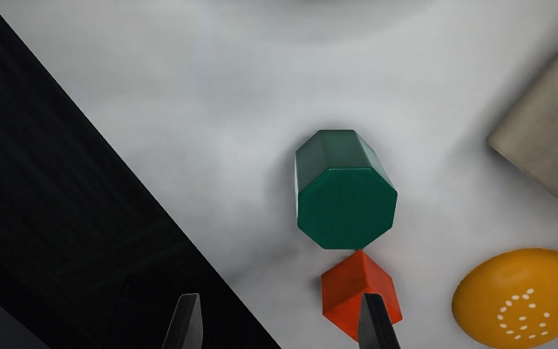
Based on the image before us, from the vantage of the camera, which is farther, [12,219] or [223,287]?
[12,219]

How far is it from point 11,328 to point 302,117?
1360mm

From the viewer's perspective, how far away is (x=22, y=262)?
117.6cm

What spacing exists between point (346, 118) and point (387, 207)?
0.154 feet

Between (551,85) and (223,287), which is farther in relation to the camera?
(223,287)

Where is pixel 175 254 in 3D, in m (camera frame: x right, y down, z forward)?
(-0.319, 0.246, 1.152)

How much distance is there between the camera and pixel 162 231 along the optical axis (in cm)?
111.3

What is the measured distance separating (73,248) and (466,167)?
4.036ft

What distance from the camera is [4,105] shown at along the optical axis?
37.06 inches

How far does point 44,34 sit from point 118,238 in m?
1.079

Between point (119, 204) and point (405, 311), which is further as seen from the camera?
point (119, 204)

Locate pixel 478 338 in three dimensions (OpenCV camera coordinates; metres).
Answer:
(0.115, 0.095, 0.216)

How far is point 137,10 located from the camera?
14.8 cm

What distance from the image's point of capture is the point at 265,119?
0.552 ft

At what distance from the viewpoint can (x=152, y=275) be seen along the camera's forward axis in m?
1.192

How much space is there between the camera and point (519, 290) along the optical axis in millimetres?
196

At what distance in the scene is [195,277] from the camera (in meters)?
1.194

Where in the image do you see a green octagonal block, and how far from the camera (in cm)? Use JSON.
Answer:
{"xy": [354, 209], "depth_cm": 14.2}
